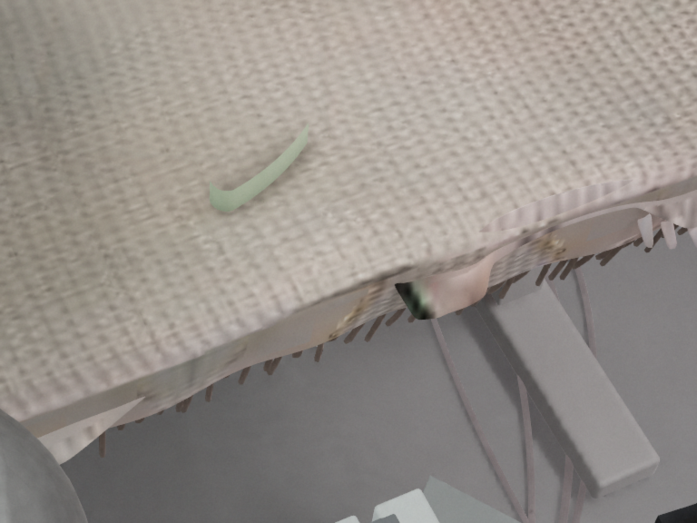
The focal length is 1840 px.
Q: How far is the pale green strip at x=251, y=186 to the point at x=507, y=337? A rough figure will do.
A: I'd say 0.8 meters.
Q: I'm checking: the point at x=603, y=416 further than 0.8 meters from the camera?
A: yes
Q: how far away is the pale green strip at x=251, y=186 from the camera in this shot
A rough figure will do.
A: It's about 1.0 meters away.
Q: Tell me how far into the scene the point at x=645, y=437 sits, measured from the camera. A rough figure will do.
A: It's about 1.7 meters away.
